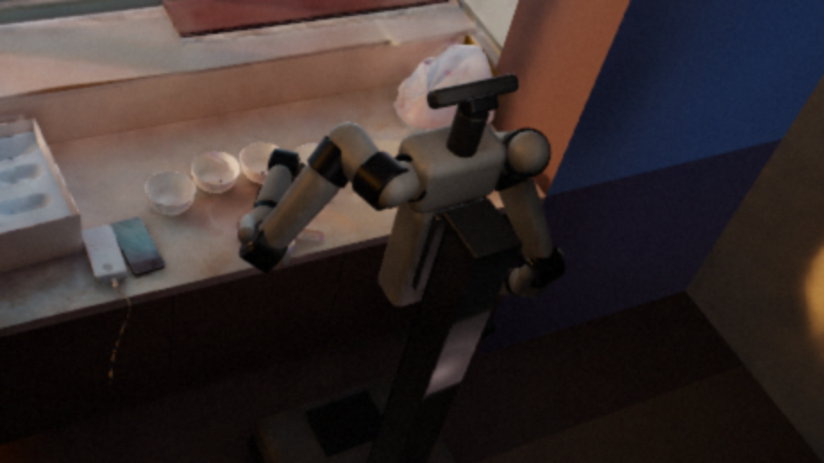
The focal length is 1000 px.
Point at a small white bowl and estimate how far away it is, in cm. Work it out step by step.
Position in the image: (208, 161)
Endpoints: (191, 171), (239, 171)
Apparent size = 239 − 191 = 48 px
Physical size ≈ 11.8 cm
Distance from the camera = focal length × physical size ÷ apparent size = 1000 × 11.8 ÷ 48 = 245.8 cm
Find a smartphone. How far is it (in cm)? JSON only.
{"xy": [145, 258], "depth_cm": 229.0}
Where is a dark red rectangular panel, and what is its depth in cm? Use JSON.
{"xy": [353, 0], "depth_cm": 281.0}
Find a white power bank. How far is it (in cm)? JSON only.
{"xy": [111, 256], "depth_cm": 225.0}
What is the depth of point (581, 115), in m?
2.49
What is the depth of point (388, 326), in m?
3.21
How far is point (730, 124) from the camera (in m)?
2.86
